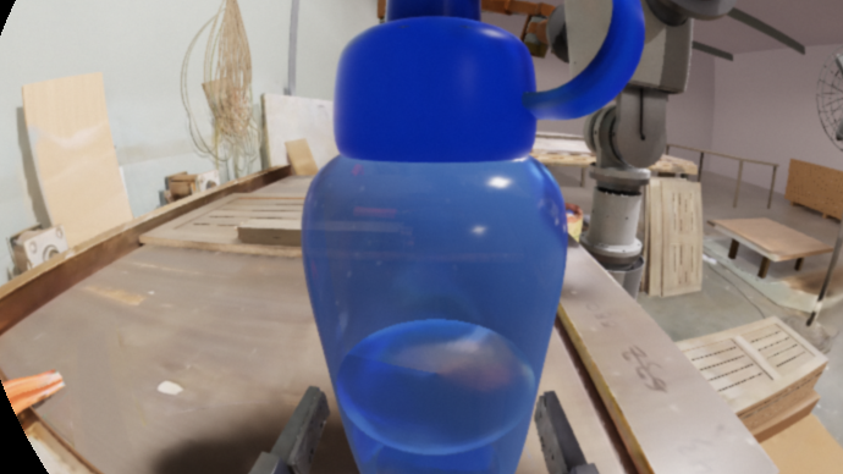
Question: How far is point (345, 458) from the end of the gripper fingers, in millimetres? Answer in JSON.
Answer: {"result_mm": 121}

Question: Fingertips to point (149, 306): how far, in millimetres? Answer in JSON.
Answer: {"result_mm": 431}

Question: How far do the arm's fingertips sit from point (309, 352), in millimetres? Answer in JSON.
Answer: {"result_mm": 214}

